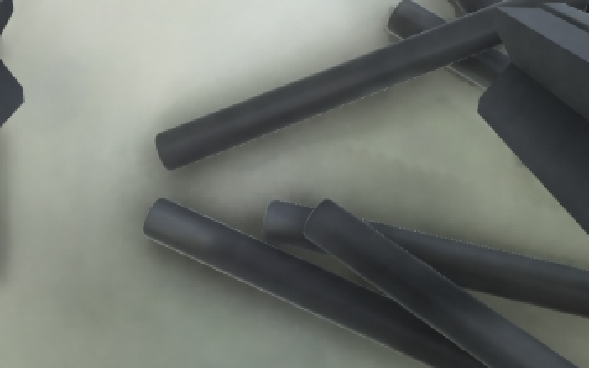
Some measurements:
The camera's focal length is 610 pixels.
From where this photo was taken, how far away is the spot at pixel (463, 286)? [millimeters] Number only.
155
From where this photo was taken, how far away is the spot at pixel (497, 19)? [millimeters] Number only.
103
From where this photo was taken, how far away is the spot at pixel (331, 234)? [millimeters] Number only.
146
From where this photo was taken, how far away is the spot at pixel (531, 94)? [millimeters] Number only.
99
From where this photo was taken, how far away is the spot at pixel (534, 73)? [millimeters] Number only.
98
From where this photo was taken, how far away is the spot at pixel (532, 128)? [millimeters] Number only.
95
